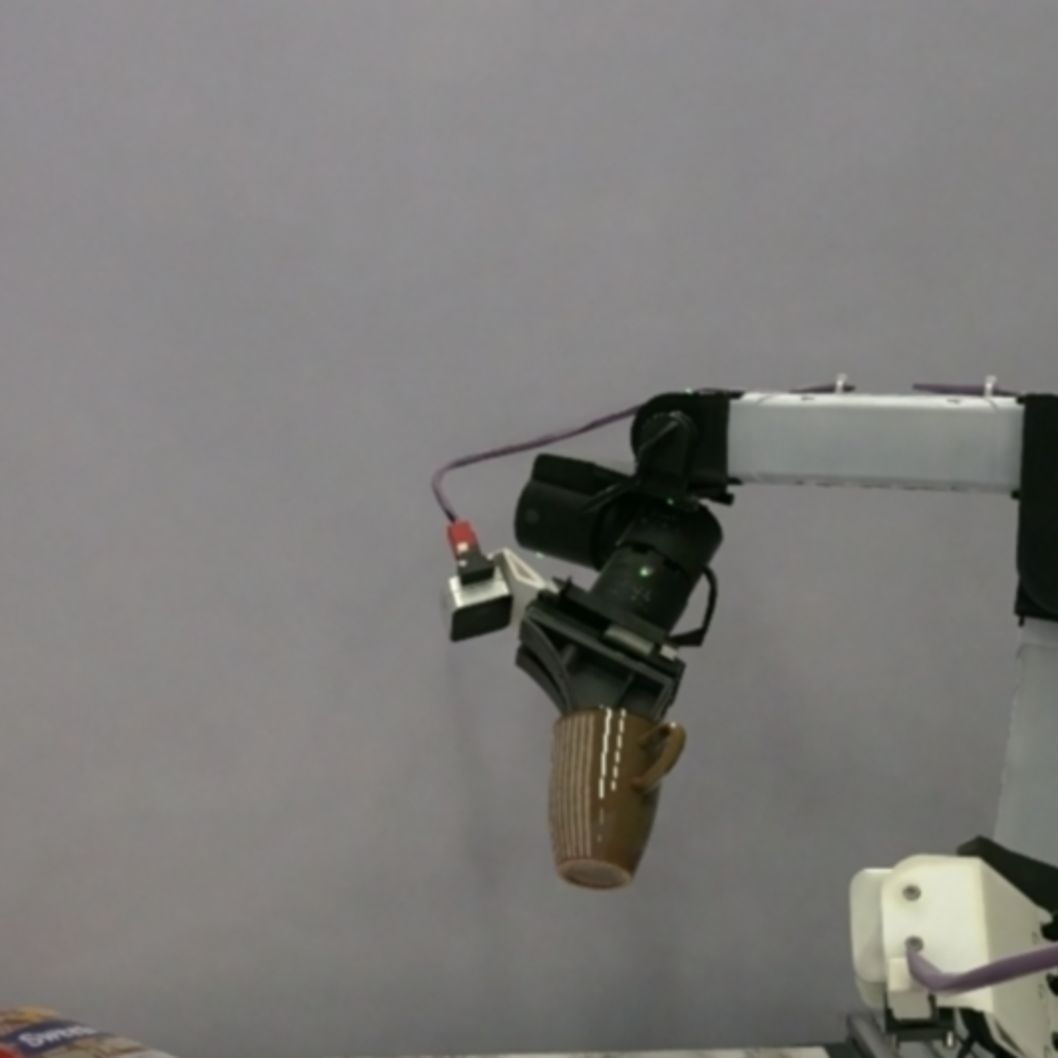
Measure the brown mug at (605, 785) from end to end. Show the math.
True size ≈ 10.0 cm
Endpoints: (580, 886), (624, 710)
Size in the image = √((624 - 580)² + (886 - 710)²) = 181 px
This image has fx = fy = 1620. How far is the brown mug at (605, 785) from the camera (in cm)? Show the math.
Depth = focal length · true size / size in the image = 1620 · 10.0 / 181 = 89.5 cm
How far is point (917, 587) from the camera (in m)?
1.252
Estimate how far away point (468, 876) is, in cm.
124.0
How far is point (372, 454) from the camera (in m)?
1.199
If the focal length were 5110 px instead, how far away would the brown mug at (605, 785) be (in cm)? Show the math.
Depth = focal length · true size / size in the image = 5110 · 10.0 / 181 = 282.3 cm
